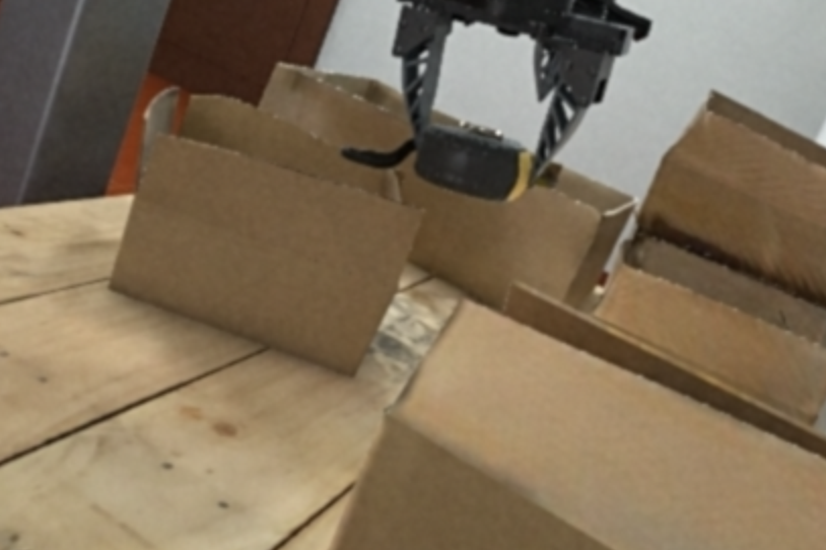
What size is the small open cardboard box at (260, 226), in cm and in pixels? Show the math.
Real span ≈ 17.7 cm
Edges: (136, 181), (399, 276)
Span in the image = √((399 - 136)² + (276 - 181)²) = 280 px
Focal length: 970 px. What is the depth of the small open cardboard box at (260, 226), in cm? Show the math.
Depth = focal length · real span / span in the image = 970 · 17.7 / 280 = 61.3 cm
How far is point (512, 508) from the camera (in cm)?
28.2
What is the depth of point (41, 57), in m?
0.857
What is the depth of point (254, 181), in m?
0.600
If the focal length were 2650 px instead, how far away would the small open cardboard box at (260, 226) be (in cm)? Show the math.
Depth = focal length · real span / span in the image = 2650 · 17.7 / 280 = 167.5 cm
